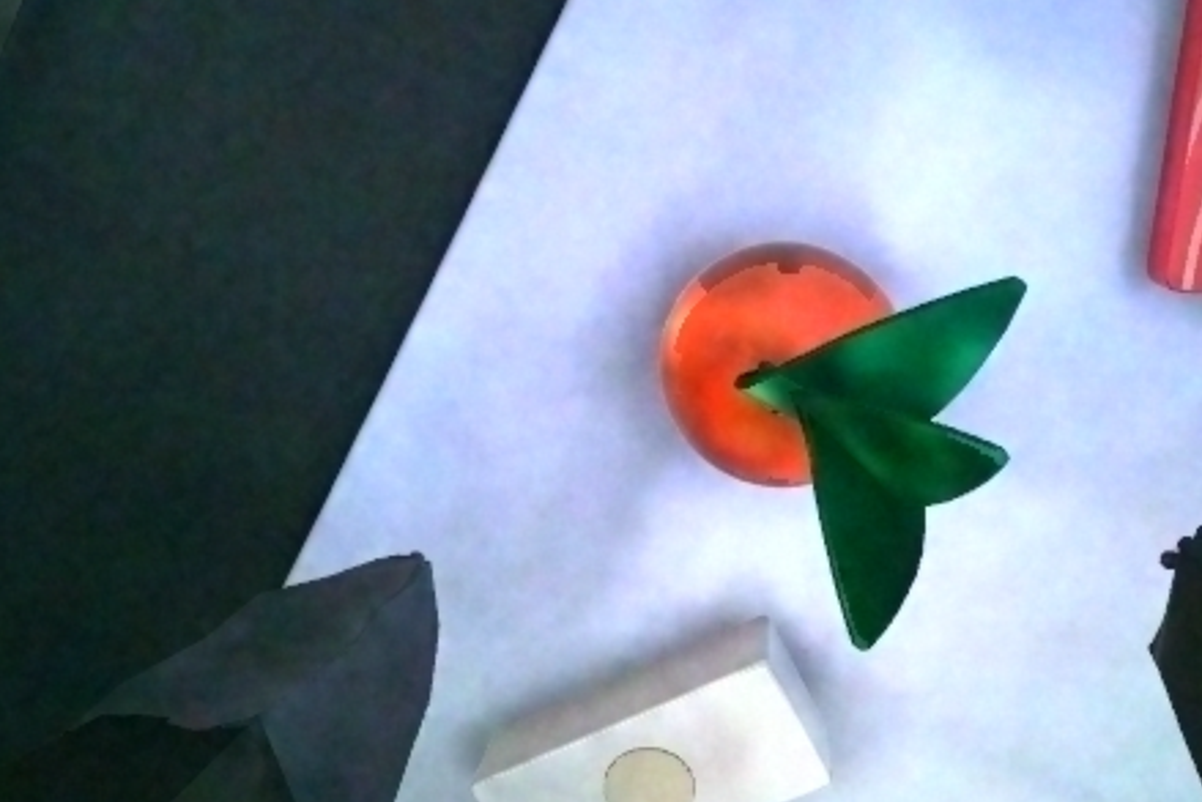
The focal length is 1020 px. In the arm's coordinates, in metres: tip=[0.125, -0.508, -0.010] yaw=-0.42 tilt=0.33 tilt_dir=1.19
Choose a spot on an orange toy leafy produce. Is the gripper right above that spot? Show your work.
Orange toy leafy produce: at (847, 422)
Going straight down, the gripper lands at: (782, 413)
Offset right in the picture ~ 0.008 m
Offset up in the picture ~ 0.005 m
Picture right, in the arm's axes = (cos(yaw), sin(yaw)) = (cos(-0.42), sin(-0.42)) = (0.913, -0.408)
Picture up, in the arm's axes = (-sin(yaw), cos(yaw)) = (0.408, 0.913)
Move = offset right * picture right + offset up * picture up = 0.008 * (0.913, -0.408) + 0.005 * (0.408, 0.913) = (0.009, 0.001) m
Goal = tip + move = (0.125, -0.508) + (0.009, 0.001) = (0.134, -0.507) m
Distance to move = sqrt(0.009**2 + 0.001**2) = 0.009 m
Lined up (within 0.02 m)? 0.009 < 0.02, so yes
